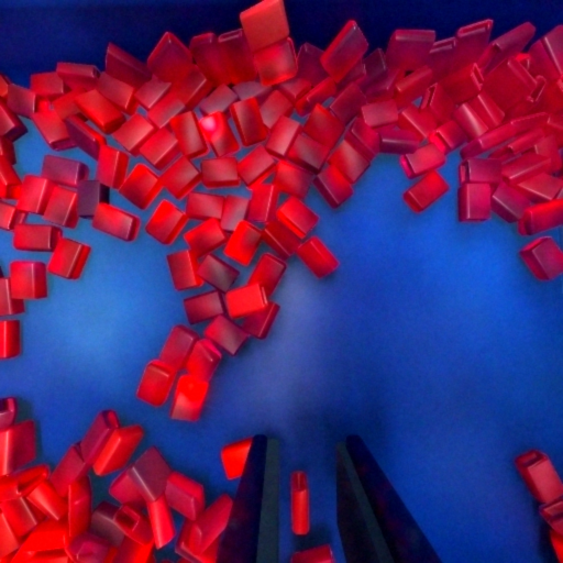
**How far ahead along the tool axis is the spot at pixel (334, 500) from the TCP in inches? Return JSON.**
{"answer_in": 0.4}

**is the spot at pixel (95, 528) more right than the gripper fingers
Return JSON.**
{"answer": false}

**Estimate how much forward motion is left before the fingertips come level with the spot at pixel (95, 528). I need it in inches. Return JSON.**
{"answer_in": 0.2}

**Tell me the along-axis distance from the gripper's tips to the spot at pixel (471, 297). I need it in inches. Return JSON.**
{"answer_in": 0.4}

